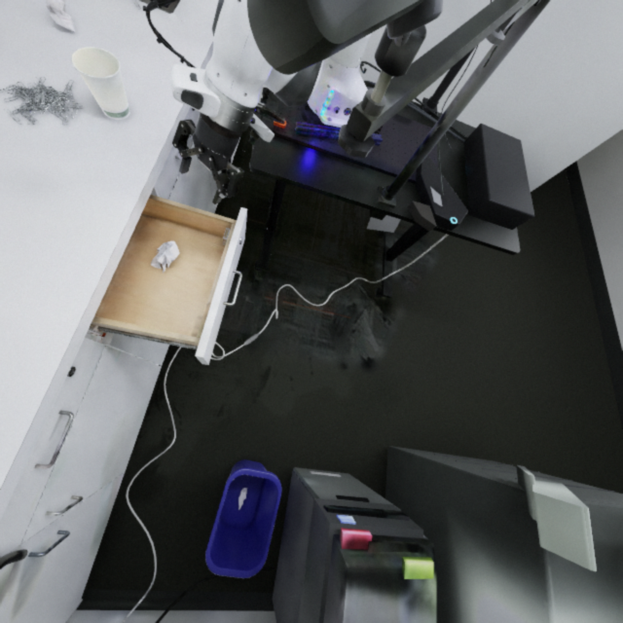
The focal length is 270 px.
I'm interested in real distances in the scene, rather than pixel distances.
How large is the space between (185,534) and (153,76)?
1640 millimetres

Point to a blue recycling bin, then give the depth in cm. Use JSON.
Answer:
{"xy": [238, 531], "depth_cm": 114.0}

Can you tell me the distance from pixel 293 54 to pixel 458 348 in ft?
6.505

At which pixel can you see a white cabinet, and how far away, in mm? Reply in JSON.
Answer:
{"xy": [90, 465], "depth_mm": 755}

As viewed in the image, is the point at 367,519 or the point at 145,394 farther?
the point at 145,394

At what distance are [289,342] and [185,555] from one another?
1.008m

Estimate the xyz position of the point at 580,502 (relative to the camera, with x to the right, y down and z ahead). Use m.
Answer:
(0.522, 0.371, 0.516)

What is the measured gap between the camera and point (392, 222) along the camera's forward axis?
61.07 inches

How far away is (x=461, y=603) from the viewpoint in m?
0.842

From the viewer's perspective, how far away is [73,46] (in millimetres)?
688

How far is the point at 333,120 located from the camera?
0.849 metres

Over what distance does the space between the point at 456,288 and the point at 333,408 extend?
1254 mm

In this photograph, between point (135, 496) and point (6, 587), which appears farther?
point (135, 496)

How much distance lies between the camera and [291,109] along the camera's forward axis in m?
0.888

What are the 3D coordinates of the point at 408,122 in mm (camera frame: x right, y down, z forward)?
(376, -735, 1032)

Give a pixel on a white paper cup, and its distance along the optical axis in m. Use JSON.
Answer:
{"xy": [115, 103], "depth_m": 0.623}

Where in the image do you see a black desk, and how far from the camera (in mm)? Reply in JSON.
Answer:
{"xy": [370, 166], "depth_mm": 913}

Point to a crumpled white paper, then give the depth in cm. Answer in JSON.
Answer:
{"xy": [171, 253], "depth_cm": 72.9}

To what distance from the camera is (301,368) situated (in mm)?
1460

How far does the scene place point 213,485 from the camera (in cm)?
120.1

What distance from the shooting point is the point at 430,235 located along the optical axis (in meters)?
2.014

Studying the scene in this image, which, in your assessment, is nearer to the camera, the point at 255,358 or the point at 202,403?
the point at 202,403
